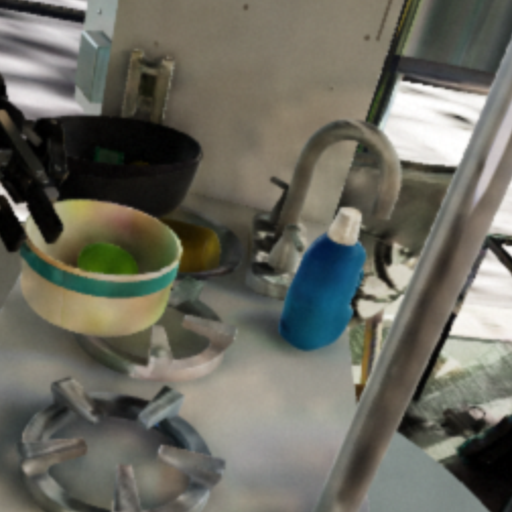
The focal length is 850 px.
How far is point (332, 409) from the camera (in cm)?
68.3
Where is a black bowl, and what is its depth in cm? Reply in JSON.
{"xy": [149, 149], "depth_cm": 91.9}
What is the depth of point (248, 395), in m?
0.68
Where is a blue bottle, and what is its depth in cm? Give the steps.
Position in the image: (307, 330)
Edges: (300, 350), (343, 244)
Size in pixels = √((343 − 300)² + (350 − 244)²) = 114 px
Real size ≈ 10.1 cm
Distance from the camera = focal length × real size ÷ size in pixels = 850 × 10.1 ÷ 114 = 75.3 cm
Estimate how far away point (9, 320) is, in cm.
69.0
